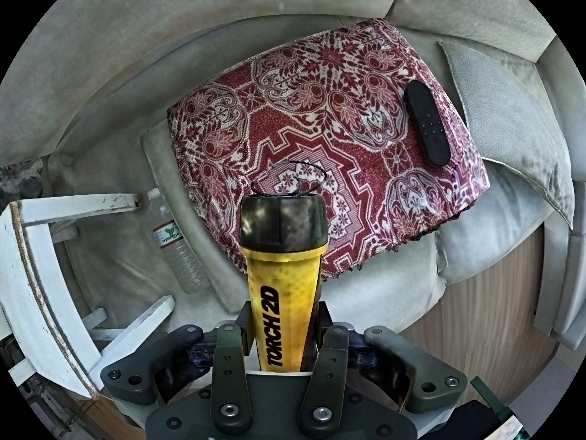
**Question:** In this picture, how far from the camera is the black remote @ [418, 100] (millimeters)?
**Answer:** Close to 211 millimeters.

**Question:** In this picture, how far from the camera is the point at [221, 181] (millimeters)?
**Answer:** Close to 271 millimeters.

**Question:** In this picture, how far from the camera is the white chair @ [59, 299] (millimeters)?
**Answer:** Close to 154 millimeters.

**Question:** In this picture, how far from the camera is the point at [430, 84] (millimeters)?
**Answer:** Close to 224 millimeters.

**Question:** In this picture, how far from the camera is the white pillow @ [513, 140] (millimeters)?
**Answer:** Close to 241 millimeters.

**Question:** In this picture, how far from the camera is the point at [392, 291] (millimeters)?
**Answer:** Close to 363 millimeters.

